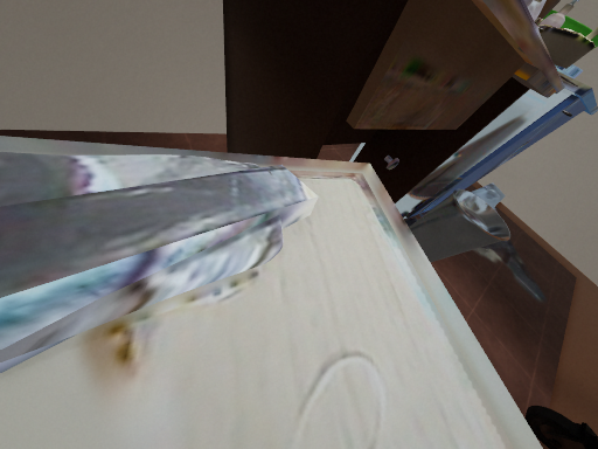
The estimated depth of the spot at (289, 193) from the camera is 0.097 meters.
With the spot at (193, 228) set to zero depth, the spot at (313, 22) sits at 0.143 meters.
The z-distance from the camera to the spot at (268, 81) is 0.316 meters.
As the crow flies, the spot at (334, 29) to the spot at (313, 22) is 0.041 meters.
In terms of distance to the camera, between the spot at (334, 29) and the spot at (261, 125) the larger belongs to the spot at (261, 125).
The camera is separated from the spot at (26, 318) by 0.043 meters.
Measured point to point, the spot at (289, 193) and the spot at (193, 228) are 0.051 meters apart.
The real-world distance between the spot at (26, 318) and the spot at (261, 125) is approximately 0.419 meters.
